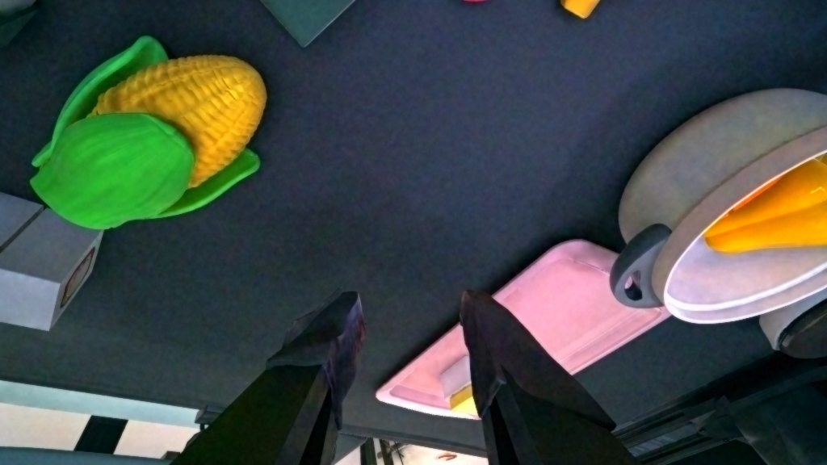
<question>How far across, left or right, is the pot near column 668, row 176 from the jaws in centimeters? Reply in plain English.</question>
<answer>The side offset from the fingertips to the pot near column 668, row 176 works out to 11.7 cm to the right.</answer>
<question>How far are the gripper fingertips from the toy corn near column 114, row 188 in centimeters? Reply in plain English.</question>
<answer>Right now, the toy corn near column 114, row 188 is 9.9 cm from the gripper tips.</answer>
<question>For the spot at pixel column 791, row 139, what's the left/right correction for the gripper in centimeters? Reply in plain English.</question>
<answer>With respect to the gripper tips, the lateral displacement of the spot at pixel column 791, row 139 is 14.1 cm to the right.</answer>
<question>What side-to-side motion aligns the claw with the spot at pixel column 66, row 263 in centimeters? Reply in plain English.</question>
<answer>The horizontal offset in the image from the tool tip to the spot at pixel column 66, row 263 is 14.4 cm to the left.</answer>
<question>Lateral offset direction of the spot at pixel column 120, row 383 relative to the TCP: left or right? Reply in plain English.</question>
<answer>To reach the spot at pixel column 120, row 383, the hand has to go left.</answer>
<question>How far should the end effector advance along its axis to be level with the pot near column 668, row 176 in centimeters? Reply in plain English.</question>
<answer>The remaining forward travel before the fingers are even with the pot near column 668, row 176 is 8.1 cm.</answer>
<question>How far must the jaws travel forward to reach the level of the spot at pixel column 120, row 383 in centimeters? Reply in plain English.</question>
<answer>Depth-wise, along the approach, the spot at pixel column 120, row 383 lies in front of the fingers by 8.6 cm.</answer>
